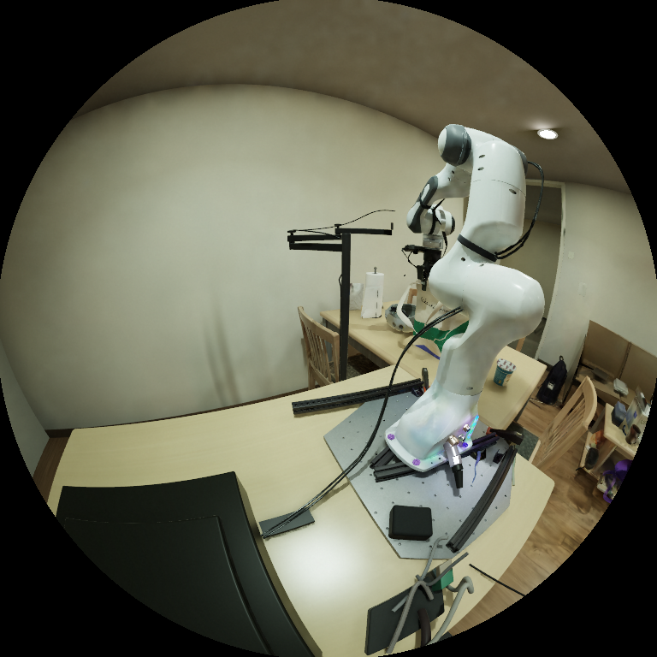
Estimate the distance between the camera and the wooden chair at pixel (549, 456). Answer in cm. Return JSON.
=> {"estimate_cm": 45.0}
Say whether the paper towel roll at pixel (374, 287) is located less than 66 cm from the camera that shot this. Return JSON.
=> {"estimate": false}
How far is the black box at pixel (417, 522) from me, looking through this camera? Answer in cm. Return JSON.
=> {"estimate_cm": 26.4}
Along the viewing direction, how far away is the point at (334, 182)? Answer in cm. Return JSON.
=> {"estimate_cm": 135.4}
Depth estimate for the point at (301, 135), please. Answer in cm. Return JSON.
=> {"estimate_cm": 112.5}
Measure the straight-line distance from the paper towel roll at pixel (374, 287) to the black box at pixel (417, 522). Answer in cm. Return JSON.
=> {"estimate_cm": 128.0}
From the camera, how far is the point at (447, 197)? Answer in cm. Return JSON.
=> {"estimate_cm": 52.9}
